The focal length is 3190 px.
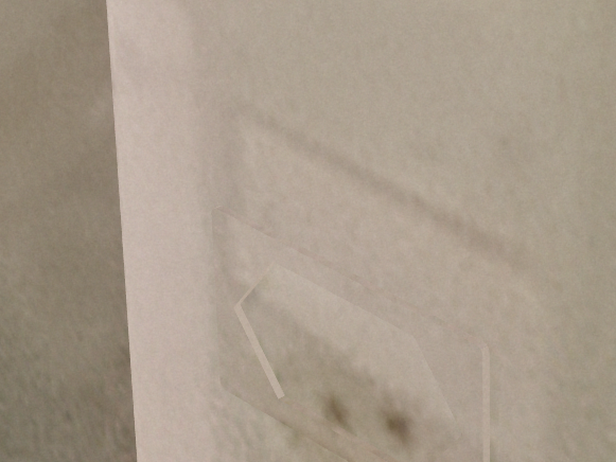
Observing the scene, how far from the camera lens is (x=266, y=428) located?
1.194ft

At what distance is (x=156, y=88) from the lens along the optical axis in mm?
355

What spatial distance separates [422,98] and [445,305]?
0.92 inches

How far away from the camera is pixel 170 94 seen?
354mm

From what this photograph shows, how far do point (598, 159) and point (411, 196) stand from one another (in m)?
0.03

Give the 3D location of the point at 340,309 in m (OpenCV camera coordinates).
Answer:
(0.004, 0.009, 0.345)

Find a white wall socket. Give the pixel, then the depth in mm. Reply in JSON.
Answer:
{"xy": [438, 295], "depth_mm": 331}

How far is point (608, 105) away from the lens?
0.987 feet

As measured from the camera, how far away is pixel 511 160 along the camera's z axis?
1.031 feet

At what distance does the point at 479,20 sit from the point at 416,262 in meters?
0.03

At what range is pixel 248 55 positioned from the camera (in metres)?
0.34

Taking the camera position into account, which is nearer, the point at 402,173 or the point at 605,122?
the point at 605,122

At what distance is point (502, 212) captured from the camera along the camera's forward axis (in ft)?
1.04

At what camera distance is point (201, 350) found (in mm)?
368

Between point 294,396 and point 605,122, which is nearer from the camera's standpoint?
point 605,122

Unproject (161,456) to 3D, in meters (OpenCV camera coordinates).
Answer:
(-0.018, 0.027, 0.383)
